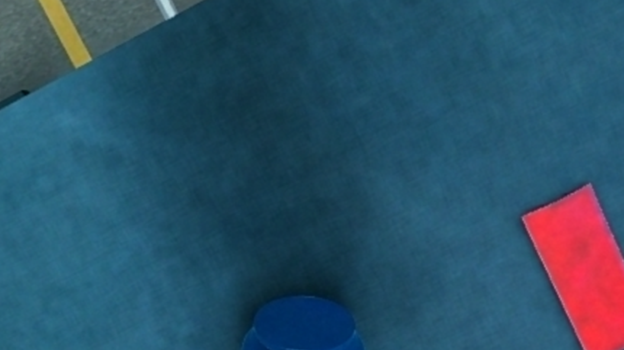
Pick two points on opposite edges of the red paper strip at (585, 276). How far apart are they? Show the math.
Physical span: about 4.4 cm
Edges: (556, 290), (622, 259)
Span in pixels = sqrt((622 - 556)^2 + (290 - 259)^2) = 73 px
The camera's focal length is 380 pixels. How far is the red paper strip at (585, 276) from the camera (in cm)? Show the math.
Depth = focal length * physical span / span in pixels = 380 * 4.4 / 73 = 22.9 cm
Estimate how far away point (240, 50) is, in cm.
22.1
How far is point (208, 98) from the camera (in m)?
0.224
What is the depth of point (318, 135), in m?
0.227
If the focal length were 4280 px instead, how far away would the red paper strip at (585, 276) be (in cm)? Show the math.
Depth = focal length * physical span / span in pixels = 4280 * 4.4 / 73 = 258.0 cm
